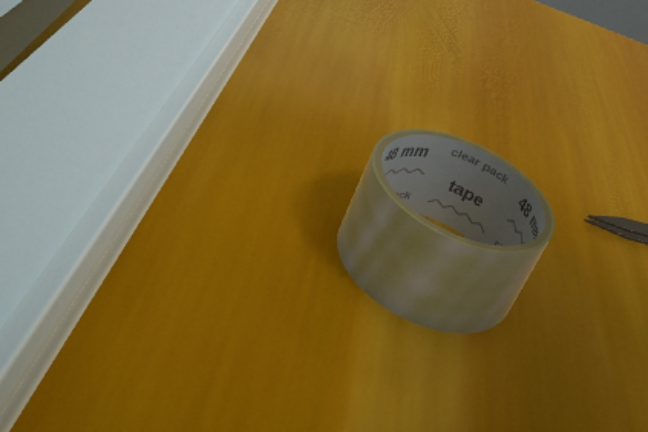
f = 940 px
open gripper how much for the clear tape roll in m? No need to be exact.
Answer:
0.08 metres
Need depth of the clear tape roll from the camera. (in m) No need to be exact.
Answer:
0.37 metres
